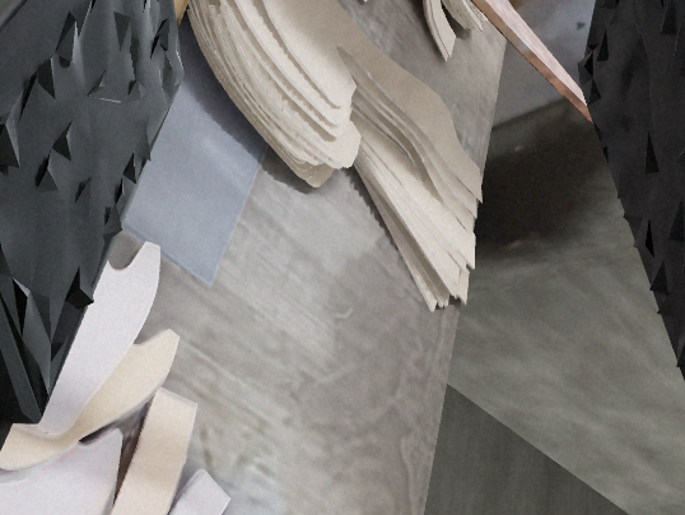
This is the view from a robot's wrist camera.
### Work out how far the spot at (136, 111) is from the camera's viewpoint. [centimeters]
7.8 cm

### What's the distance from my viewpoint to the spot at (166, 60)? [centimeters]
8.8 cm

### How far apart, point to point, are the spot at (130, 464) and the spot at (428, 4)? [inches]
16.3 in

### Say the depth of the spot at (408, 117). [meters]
0.517 m

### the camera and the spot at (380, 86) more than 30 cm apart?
yes

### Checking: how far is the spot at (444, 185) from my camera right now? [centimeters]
55.7 cm

